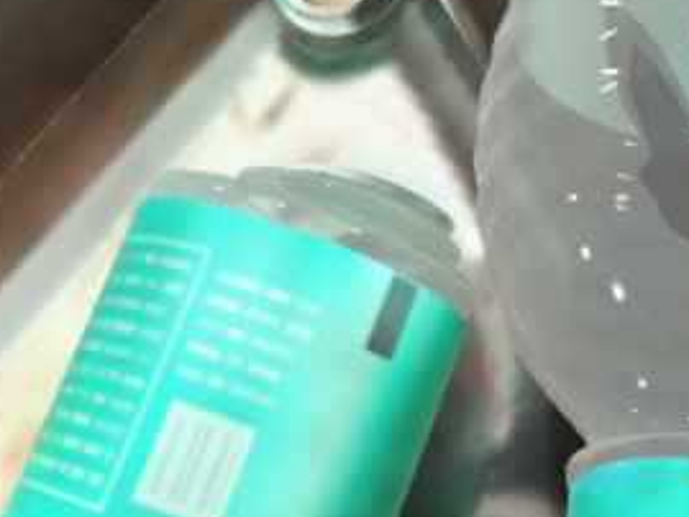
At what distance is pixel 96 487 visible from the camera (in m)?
0.21

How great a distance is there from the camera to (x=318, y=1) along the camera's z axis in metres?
0.29

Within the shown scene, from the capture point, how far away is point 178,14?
299 millimetres

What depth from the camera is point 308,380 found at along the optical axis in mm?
215

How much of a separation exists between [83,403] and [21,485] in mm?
17

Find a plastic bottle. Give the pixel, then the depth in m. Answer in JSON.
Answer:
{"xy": [306, 359], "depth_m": 0.215}

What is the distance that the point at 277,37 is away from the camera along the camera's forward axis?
292 mm

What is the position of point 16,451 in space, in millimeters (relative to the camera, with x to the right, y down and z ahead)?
(-62, 37, 282)

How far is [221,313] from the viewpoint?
8.52 inches

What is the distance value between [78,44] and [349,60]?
0.05 meters

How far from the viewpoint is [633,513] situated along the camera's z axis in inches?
6.46

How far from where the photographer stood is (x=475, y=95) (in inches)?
10.96

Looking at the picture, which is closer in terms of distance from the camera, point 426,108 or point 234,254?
point 234,254

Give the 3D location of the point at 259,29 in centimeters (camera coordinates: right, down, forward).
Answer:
(-1.7, -4.6, 29.3)

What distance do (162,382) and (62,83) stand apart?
0.10 m

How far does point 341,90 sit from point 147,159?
0.135 ft

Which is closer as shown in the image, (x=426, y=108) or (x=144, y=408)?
(x=144, y=408)
